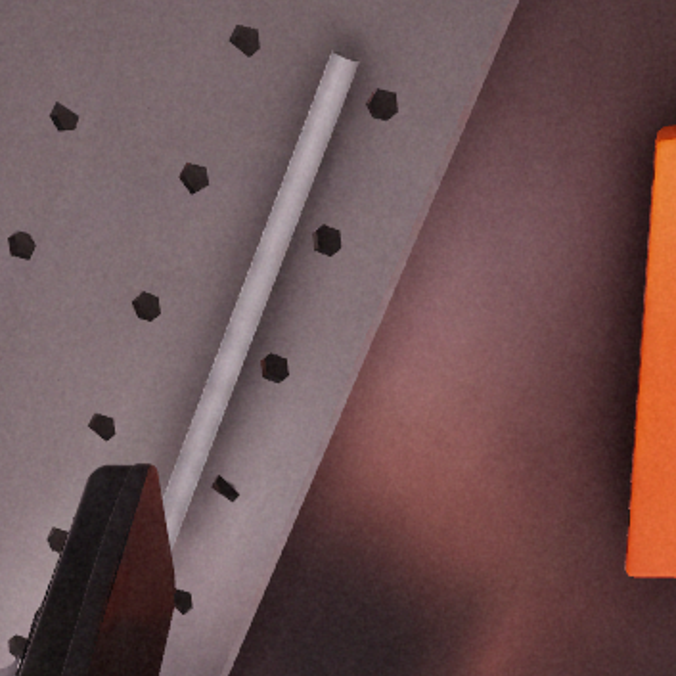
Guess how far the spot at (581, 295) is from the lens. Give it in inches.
8.4 inches

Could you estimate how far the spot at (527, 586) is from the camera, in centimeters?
23.3 centimeters

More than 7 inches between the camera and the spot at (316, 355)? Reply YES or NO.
YES

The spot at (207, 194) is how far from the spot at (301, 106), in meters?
0.023 meters

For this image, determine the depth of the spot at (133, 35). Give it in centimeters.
21.0 centimeters

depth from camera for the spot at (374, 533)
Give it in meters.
0.238 meters

